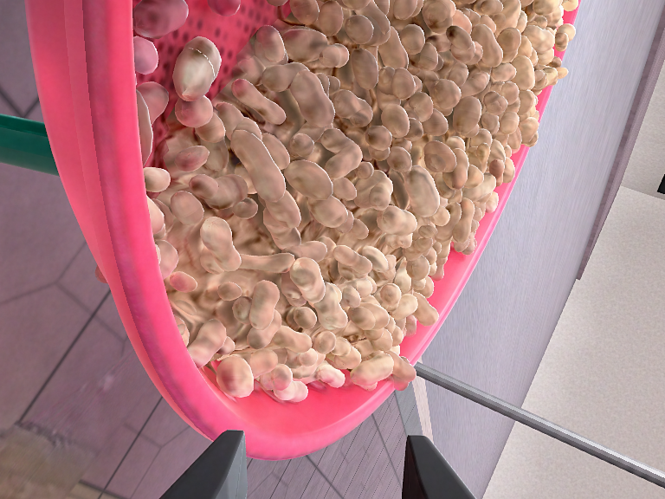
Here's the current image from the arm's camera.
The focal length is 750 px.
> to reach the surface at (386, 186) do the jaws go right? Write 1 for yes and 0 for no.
1
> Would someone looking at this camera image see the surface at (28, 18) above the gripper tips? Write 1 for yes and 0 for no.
1.
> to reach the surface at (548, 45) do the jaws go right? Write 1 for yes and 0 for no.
1
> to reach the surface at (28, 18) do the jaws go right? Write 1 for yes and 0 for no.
0
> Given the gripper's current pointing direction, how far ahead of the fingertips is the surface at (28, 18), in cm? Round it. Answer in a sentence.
Looking down the gripper's axis, the fingertips are behind the surface at (28, 18) by 11 cm.
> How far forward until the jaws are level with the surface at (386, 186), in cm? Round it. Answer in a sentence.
Moving straight along its axis, the tool tip reaches the level of the surface at (386, 186) after 23 cm.
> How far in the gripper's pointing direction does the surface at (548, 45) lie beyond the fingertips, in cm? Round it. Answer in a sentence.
The approach-axis offset between the TCP and the surface at (548, 45) is 37 cm.
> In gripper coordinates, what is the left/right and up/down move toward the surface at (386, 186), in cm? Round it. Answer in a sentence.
In the gripper frame, pointing the fingers straight at the surface at (386, 186) calls for a shift of 2 cm right and 5 cm down.
